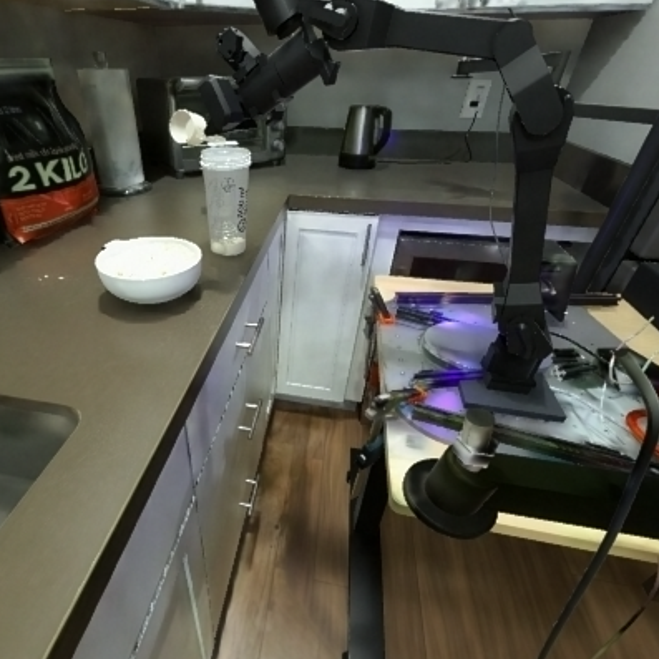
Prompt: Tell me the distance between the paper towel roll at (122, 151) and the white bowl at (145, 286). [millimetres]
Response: 734

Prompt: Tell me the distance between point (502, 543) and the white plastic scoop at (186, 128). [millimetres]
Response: 1481

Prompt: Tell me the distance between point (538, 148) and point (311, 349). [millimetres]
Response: 1072

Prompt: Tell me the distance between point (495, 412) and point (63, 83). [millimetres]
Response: 1324

